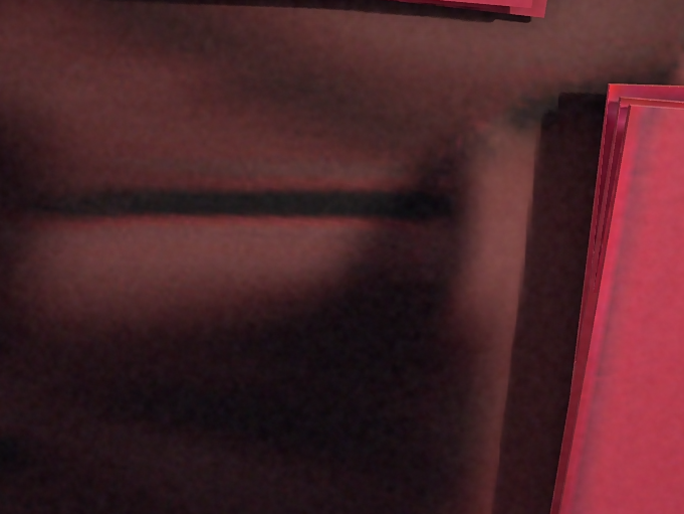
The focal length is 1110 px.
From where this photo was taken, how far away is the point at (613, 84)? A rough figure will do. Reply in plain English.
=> Maybe 17 centimetres.
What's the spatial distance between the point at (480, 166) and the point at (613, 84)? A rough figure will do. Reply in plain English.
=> About 3 centimetres apart.
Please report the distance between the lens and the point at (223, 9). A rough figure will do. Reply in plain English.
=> I'd estimate 18 centimetres.
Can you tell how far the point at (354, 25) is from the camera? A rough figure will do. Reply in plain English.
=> The camera is 18 centimetres from the point at (354, 25).
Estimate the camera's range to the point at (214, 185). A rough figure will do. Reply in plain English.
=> 19 centimetres from the camera.
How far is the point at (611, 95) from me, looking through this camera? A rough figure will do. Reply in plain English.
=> I'd say 17 centimetres.
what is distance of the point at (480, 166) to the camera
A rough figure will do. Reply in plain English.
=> Depth: 19 centimetres.
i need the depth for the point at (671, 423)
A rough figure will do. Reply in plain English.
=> Roughly 18 centimetres.
